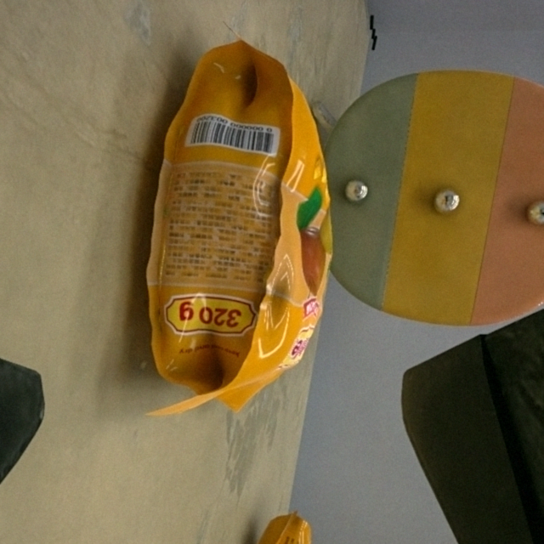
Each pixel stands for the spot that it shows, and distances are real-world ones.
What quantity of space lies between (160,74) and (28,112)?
74 mm

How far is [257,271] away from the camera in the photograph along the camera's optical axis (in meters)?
0.18

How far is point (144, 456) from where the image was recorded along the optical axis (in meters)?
0.23

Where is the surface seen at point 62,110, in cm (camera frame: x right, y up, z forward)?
(-6.9, 5.4, 14.3)

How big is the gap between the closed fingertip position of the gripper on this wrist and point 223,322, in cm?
8.1

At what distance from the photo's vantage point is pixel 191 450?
0.918 feet

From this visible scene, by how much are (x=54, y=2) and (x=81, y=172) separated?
0.05 metres

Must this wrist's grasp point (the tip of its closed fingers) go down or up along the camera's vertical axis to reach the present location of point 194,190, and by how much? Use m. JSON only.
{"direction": "up", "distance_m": 0.053}

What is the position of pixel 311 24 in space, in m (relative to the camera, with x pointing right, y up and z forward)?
(0.035, 0.222, 0.386)

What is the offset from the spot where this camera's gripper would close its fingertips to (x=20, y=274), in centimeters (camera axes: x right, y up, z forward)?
(-6.9, 1.9, 3.4)

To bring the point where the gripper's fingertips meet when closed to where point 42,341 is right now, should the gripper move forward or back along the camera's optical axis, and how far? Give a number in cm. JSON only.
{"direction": "forward", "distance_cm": 4.6}

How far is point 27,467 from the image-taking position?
0.497 feet

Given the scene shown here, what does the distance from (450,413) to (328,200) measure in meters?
0.16

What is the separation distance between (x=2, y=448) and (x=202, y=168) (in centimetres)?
11.9

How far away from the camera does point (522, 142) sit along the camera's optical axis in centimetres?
36.5

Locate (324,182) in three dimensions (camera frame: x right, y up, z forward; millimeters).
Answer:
(26, 44, 213)

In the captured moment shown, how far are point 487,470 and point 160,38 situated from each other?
19.5 centimetres

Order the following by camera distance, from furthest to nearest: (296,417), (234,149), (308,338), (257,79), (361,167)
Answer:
(296,417) → (361,167) → (308,338) → (257,79) → (234,149)

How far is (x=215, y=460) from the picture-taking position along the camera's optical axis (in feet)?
1.06

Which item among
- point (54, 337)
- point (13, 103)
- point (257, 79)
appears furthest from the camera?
point (257, 79)

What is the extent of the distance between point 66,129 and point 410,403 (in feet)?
0.45

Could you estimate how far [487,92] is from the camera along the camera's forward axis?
0.37m

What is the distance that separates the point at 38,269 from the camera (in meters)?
0.14

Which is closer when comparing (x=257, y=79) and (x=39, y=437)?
(x=39, y=437)

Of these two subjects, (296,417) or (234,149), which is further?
(296,417)

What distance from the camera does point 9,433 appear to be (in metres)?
0.09

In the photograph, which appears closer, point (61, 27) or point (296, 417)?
point (61, 27)
